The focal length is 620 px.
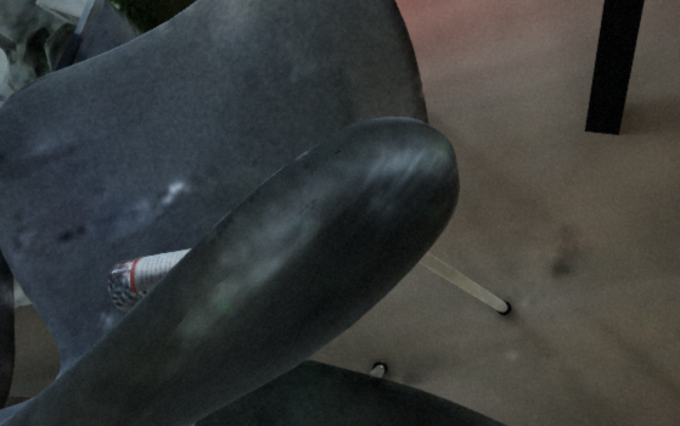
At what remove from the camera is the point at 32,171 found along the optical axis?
0.72 metres

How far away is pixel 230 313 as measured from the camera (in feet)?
0.77

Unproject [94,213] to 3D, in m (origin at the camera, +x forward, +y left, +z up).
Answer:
(0.701, 0.276, -0.001)

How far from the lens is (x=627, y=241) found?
2.950 feet

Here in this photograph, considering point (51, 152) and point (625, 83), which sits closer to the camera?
point (51, 152)

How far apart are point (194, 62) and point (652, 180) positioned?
0.67 meters

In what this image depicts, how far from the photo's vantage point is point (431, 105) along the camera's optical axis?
1054 millimetres

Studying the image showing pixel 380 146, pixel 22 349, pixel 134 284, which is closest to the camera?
pixel 380 146

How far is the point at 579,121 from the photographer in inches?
37.80

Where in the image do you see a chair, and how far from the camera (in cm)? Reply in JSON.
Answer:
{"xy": [201, 121], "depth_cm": 69.3}

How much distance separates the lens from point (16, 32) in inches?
56.86

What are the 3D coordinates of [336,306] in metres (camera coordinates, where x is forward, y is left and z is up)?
(0.356, 0.002, -0.054)

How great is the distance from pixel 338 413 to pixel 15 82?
4.073ft

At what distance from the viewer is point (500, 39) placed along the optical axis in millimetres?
1035

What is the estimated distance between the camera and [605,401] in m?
0.87

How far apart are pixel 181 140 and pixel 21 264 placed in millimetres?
224

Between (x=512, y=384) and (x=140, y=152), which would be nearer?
(x=140, y=152)

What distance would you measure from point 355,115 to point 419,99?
0.07m
